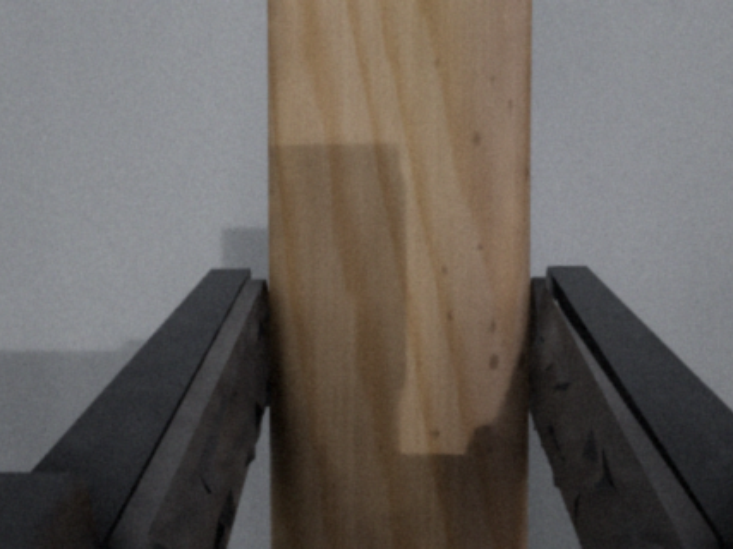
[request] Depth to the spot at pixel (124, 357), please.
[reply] 17.8cm
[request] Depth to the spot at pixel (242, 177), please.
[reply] 17.4cm
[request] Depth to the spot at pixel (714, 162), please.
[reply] 16.9cm
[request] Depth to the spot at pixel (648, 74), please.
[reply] 16.9cm
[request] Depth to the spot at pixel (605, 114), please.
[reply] 17.0cm
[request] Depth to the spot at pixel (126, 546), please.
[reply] 3.4cm
